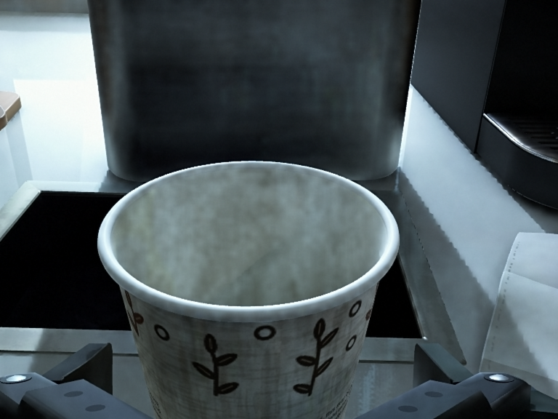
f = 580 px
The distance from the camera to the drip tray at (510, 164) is 443 mm.
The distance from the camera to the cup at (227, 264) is 223 mm.
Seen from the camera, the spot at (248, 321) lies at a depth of 136 mm.
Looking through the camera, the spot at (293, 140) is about 438 mm away.
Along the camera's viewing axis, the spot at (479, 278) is 347 mm out.
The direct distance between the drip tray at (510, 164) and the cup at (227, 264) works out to 301 mm.
